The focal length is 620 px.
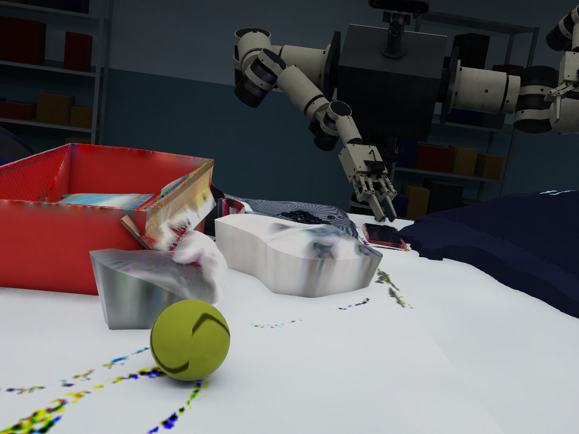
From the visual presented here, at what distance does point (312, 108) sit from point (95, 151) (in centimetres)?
62.7

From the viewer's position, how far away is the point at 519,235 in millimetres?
1160

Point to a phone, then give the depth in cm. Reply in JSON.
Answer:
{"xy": [368, 234], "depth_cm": 121.9}

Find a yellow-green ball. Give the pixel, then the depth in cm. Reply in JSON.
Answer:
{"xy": [193, 346], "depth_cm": 52.5}

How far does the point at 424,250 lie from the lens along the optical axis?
1.14 m

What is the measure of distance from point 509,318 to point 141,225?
1.683ft

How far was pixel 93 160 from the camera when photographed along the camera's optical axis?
103.4 centimetres

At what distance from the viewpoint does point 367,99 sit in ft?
5.95

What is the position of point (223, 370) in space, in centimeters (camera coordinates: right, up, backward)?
(-6.2, -14.5, -58.8)

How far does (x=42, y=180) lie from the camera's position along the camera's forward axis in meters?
0.94

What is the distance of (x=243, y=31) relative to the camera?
1.87 meters

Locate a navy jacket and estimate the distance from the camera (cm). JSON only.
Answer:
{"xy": [532, 283], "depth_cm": 98.9}

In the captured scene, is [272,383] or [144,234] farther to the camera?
[144,234]

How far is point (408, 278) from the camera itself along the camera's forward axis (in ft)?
3.24

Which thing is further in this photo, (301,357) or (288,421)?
(301,357)

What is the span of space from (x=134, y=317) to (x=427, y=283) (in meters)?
0.50

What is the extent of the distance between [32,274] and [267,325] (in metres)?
0.28

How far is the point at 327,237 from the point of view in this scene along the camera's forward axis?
862mm

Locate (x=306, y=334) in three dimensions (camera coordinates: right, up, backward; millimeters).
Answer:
(19, -133, -702)

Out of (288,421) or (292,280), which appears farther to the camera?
(292,280)
